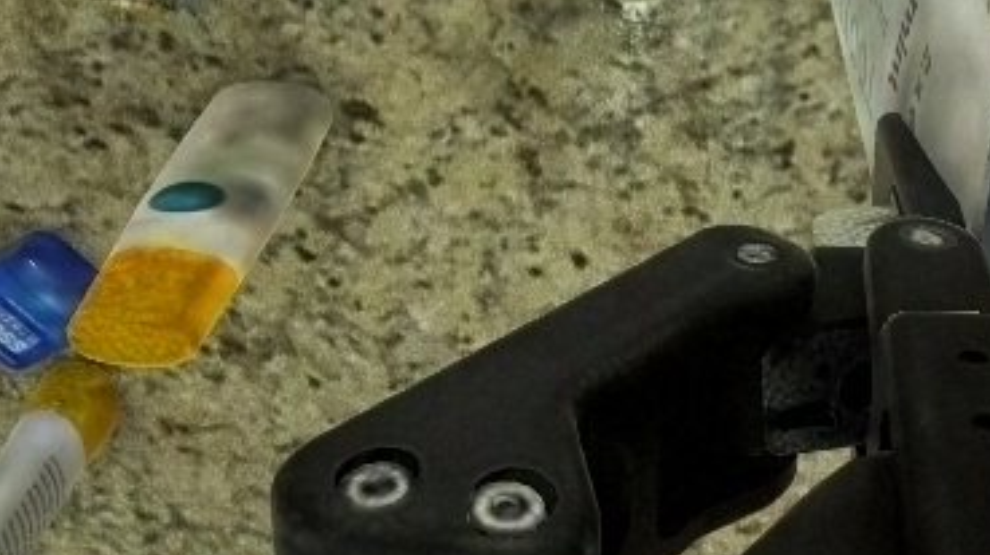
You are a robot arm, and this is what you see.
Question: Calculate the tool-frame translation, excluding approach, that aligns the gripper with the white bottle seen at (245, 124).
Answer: left 7.1 inches; down 2.9 inches

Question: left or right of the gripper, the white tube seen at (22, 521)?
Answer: left

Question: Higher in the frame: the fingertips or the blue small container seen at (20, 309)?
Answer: the fingertips

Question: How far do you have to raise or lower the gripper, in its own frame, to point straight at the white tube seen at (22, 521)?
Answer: down 8.5 inches

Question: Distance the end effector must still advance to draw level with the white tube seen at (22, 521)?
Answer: 7.0 inches

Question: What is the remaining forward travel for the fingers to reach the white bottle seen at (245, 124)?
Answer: 7.7 inches

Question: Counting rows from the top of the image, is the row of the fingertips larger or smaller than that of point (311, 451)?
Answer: smaller

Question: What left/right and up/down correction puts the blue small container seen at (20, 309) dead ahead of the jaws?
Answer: left 11.1 inches; down 6.2 inches

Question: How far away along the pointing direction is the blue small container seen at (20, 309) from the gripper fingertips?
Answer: 8.7 inches

